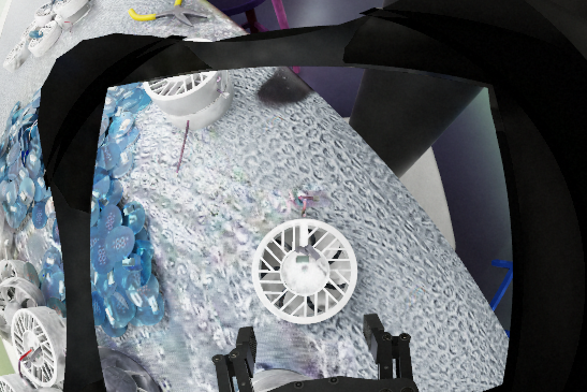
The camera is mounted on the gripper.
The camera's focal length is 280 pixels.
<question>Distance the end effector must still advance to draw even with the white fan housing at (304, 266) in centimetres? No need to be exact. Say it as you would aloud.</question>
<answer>four centimetres</answer>
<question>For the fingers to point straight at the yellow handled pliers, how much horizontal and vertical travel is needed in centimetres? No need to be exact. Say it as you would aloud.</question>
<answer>left: fifteen centimetres, up: thirty centimetres</answer>
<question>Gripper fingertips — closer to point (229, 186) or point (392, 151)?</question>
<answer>point (229, 186)</answer>
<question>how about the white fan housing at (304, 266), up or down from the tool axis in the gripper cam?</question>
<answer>up</answer>
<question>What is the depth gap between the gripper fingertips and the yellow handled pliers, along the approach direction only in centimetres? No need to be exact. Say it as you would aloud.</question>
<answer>twenty-two centimetres</answer>
